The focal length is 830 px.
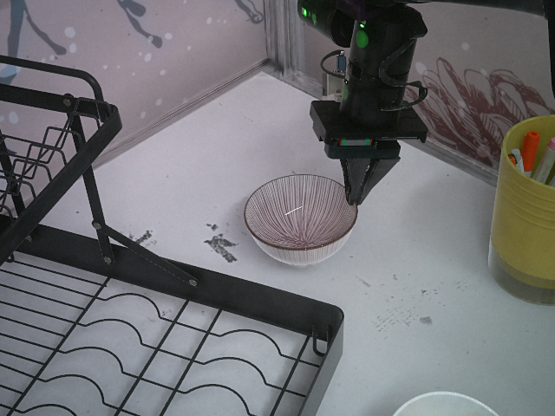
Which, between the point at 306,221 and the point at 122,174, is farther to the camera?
the point at 122,174

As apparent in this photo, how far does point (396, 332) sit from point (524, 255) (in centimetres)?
14.1

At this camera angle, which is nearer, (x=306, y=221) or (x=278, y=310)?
(x=278, y=310)

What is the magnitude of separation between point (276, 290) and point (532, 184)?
246 millimetres

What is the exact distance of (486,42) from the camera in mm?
954

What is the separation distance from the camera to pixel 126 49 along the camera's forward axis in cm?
103.1

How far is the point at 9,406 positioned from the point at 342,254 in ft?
1.214

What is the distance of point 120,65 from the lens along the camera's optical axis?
3.400 feet

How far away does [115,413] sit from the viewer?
713 mm

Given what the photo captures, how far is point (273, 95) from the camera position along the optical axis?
1.115 m

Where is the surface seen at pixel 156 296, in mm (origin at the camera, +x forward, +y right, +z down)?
(850, -125, 92)

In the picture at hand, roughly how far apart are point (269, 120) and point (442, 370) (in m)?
0.436

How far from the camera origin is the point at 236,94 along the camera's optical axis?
3.673 ft

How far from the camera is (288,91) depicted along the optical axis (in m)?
1.121

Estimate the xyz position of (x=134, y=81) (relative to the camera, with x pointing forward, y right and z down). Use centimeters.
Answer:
(106.4, -18.5, -16.4)

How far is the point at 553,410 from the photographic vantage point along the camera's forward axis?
73.3 centimetres

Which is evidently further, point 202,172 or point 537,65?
point 202,172
